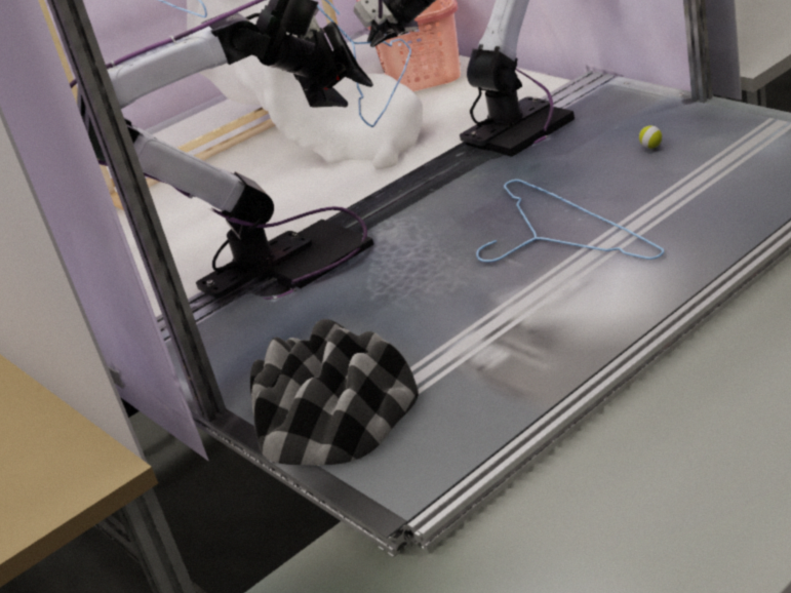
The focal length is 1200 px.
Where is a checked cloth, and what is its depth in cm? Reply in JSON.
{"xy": [293, 386], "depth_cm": 158.4}
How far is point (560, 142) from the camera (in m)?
2.30
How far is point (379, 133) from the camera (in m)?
2.38
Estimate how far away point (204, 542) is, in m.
2.64
